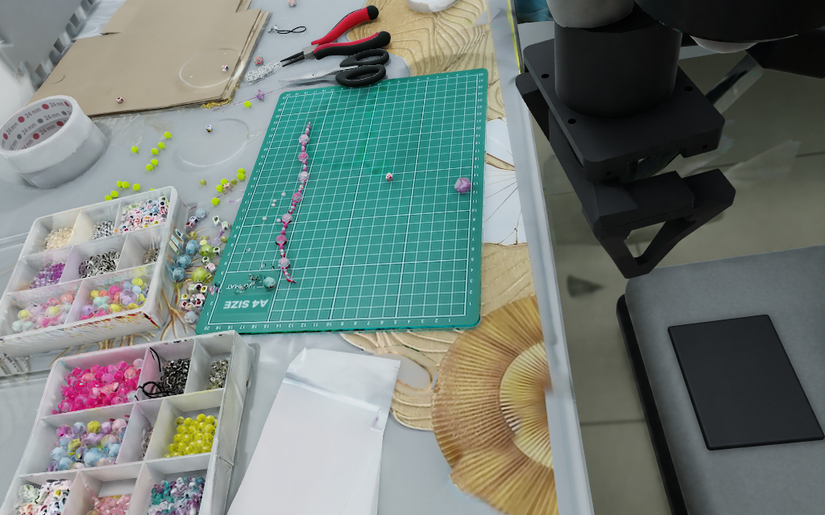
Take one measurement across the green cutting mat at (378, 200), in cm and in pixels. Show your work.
Physical size: about 21.8 cm
Opposite edges: (240, 205), (484, 197)
Size in pixels = sqrt((484 - 240)^2 + (205 - 197)^2) = 244 px
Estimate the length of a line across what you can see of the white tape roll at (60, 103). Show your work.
Physical size: about 8.8 cm
Opposite edges: (4, 159), (80, 108)
Size in pixels = sqrt((80 - 4)^2 + (159 - 108)^2) = 92 px
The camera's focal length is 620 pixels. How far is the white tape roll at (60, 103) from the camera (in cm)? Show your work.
Distance = focal length * physical size / size in pixels = 620 * 8.8 / 92 = 59.3 cm
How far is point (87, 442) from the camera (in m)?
0.411
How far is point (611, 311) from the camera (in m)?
1.244
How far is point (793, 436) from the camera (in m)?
0.828
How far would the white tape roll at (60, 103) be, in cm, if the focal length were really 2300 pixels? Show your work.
Distance = focal length * physical size / size in pixels = 2300 * 8.8 / 92 = 220.0 cm
